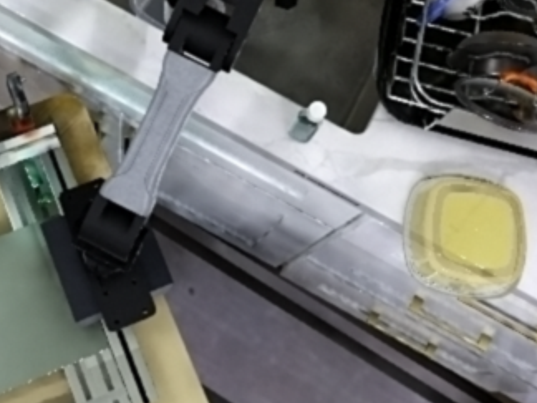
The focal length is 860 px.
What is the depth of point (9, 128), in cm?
137.6
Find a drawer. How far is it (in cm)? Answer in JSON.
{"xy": [426, 345], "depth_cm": 183.8}
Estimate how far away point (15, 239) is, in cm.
130.3
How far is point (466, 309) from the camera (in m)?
1.429
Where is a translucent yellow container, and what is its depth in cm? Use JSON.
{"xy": [463, 231], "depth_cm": 114.2}
